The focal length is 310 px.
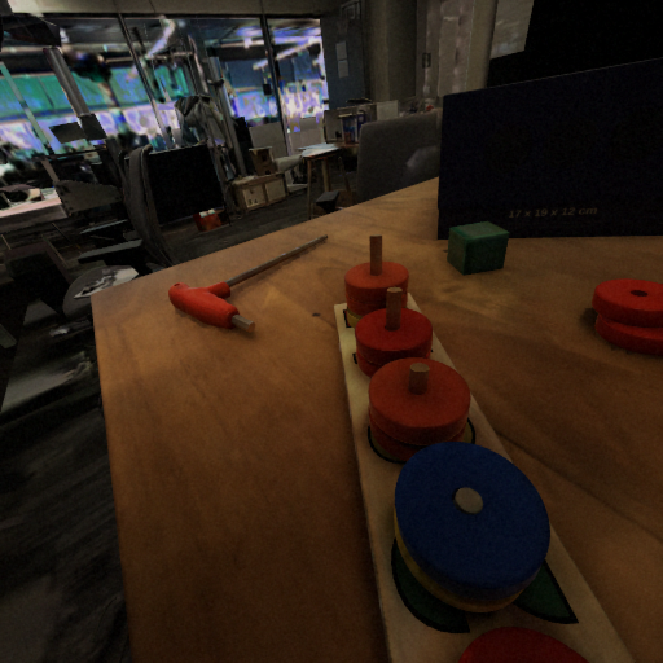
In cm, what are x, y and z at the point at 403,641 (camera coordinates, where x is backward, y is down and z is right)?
(-7.6, 7.6, 1.8)

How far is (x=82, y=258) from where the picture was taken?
116.3cm

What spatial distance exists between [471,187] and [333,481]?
0.279 m

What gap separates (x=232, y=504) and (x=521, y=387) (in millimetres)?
140

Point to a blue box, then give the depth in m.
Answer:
(484,149), 0.264 m

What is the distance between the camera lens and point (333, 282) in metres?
0.273

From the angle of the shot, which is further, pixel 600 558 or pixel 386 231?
pixel 386 231

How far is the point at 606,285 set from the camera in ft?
0.573

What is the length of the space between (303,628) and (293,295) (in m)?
0.210

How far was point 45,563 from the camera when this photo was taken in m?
0.946

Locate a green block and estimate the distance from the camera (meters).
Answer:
(488, 250), 0.239 meters

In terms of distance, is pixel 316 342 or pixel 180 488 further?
pixel 316 342

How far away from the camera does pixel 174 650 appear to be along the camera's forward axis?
9.0 centimetres

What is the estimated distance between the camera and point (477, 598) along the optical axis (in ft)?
0.231

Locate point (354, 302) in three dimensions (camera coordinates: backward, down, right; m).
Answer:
(-0.174, -0.016, 0.013)

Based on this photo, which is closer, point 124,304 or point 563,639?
point 563,639

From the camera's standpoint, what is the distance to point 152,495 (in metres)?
0.131

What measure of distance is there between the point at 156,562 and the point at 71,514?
137.9 centimetres

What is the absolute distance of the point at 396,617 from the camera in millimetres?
79

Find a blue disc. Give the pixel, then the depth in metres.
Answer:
[496, 562], 0.069 metres
